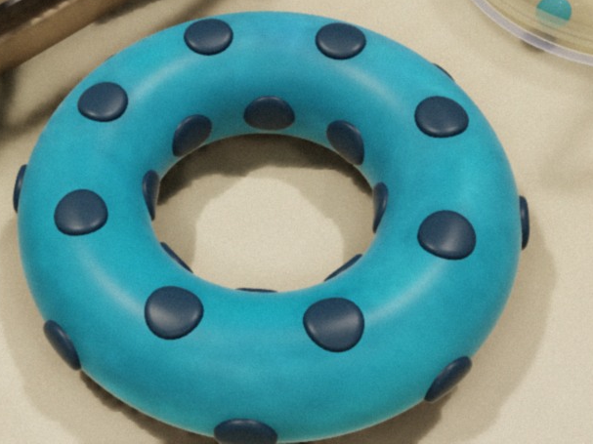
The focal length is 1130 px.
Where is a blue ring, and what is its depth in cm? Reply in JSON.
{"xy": [91, 305], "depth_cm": 19.8}
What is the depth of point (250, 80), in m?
0.231
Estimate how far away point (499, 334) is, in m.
0.215
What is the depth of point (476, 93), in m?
0.253
